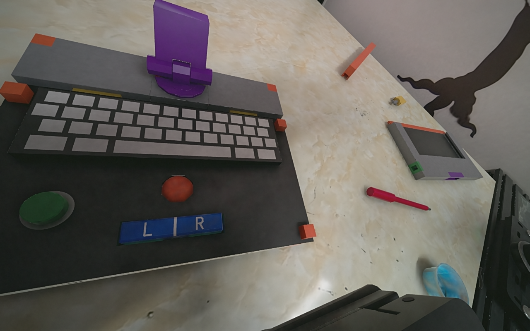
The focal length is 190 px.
Looking at the picture, what's the actual width of the trackball? (Unit: centimetres)
2.0 centimetres
Of the two, the trackball and the hinge, which is closest to the camera?
The trackball
